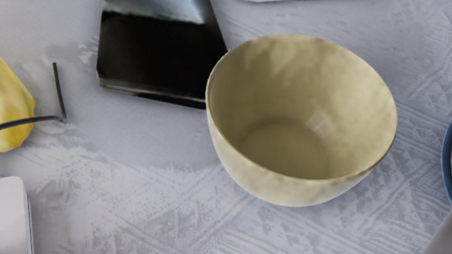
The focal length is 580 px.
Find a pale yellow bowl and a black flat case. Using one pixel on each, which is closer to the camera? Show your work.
Pale yellow bowl: at (333, 121), depth: about 41.2 cm
Black flat case: at (149, 24), depth: about 46.2 cm
Depths: 41.2 < 46.2
Answer: pale yellow bowl
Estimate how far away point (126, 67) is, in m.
0.433
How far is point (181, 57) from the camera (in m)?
0.444
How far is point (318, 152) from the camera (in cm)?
41.1
